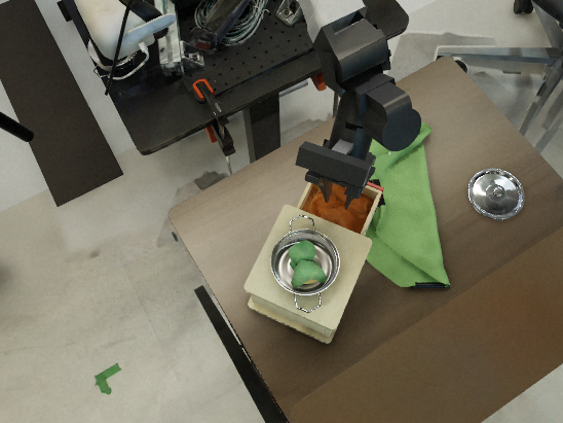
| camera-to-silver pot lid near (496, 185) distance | 99.4cm |
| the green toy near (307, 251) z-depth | 80.3cm |
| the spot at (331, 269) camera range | 82.6cm |
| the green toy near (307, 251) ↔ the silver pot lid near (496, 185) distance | 40.5cm |
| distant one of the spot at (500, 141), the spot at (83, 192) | The spot at (83, 192) |
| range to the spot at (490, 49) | 182.1cm |
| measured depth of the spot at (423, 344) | 76.8cm |
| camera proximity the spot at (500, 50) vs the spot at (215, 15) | The spot at (215, 15) |
